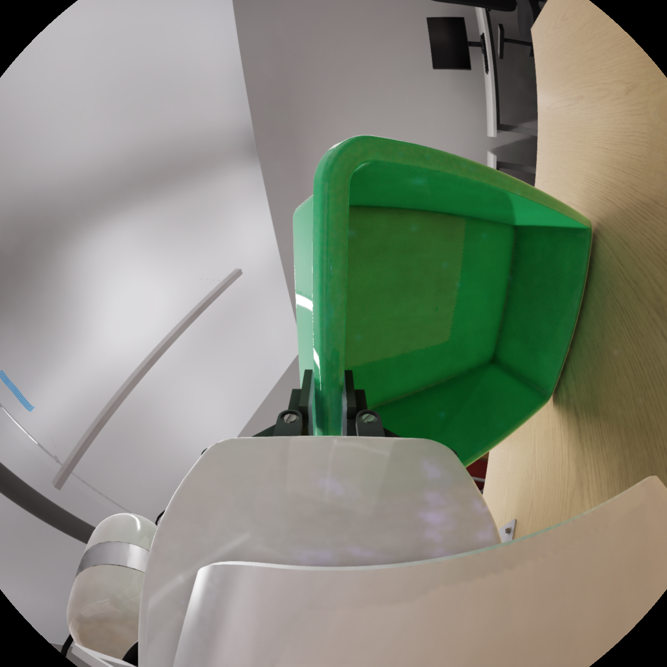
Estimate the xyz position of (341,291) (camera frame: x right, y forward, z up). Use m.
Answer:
(0.003, 0.130, 0.019)

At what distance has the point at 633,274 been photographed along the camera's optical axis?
0.176 metres

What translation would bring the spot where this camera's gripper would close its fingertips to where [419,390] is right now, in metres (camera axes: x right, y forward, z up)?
(0.122, 0.204, -0.044)

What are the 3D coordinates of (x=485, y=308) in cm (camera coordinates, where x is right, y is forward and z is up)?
(23.0, 39.5, 3.8)

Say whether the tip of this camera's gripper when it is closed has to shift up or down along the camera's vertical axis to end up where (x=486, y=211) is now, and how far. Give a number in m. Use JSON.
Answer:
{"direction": "up", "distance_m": 0.167}

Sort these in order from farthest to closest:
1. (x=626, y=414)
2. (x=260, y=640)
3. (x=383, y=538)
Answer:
1. (x=626, y=414)
2. (x=383, y=538)
3. (x=260, y=640)

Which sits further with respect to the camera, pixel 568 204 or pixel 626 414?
pixel 568 204

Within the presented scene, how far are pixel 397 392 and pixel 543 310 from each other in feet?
0.861

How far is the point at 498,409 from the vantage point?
1.165ft

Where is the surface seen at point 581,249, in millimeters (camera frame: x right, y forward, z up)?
(346, 287, 116)

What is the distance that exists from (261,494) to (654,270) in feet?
1.097

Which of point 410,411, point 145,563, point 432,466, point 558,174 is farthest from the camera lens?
point 558,174

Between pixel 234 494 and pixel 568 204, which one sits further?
pixel 568 204

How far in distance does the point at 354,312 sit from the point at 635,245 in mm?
319

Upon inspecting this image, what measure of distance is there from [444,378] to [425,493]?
1.174ft

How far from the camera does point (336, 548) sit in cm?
5.8

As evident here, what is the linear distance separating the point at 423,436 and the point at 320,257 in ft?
0.892

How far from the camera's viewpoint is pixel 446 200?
217 mm

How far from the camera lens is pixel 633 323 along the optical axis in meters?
0.175

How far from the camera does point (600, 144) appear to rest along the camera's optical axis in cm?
20.5

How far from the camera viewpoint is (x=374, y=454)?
95 millimetres

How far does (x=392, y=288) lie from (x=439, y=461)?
0.756 ft

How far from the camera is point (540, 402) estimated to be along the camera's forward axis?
14.35 inches

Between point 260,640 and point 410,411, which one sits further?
point 410,411

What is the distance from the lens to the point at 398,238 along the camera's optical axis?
0.281 m

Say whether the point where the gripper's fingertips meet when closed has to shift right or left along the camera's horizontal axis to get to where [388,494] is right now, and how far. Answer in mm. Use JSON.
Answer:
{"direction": "right", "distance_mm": 19}

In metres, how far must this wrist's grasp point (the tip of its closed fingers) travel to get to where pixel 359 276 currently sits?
0.134
